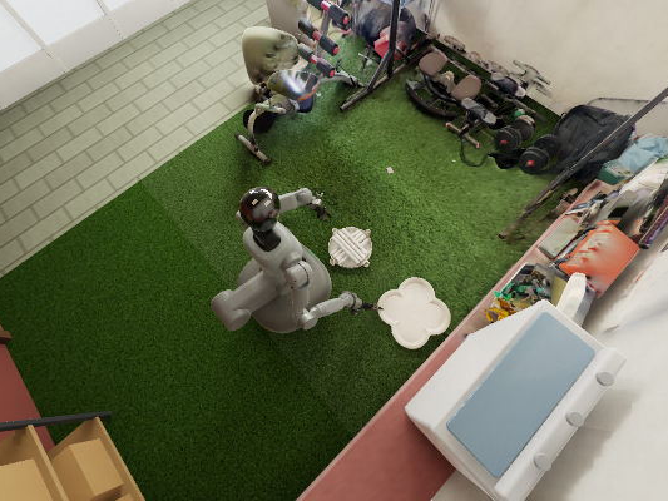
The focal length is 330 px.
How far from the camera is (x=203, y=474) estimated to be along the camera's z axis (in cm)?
195.7

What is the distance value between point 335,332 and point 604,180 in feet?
7.135

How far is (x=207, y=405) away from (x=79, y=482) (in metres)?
0.669

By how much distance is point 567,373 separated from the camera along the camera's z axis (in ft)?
3.674

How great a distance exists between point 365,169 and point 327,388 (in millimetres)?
1686

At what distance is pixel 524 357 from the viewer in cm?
114.7

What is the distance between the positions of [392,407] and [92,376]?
1975mm

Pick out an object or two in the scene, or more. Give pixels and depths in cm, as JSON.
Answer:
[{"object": "long dark pole", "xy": [560, 178], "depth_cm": 229.8}, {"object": "exercise bench", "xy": [290, 89], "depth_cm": 252.5}, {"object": "dumbbell", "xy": [547, 150], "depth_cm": 259.6}, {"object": "white clover-shaped tray", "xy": [415, 317], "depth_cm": 220.0}, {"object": "exercise machine", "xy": [479, 118], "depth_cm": 259.2}, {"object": "white round tray", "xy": [354, 264], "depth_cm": 239.4}]

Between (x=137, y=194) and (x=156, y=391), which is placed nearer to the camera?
(x=156, y=391)

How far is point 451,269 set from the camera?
2344 mm

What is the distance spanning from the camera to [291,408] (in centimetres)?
206.1

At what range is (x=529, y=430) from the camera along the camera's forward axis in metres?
1.064

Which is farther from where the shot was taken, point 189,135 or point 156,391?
point 189,135

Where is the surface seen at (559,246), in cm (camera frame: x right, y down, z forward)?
(141.3, -2.8, 206.0)

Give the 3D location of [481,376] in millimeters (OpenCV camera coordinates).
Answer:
(514, 438, 1144)

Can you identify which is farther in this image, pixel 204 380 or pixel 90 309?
pixel 90 309

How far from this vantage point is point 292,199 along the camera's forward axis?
2087 millimetres

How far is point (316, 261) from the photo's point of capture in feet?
7.069
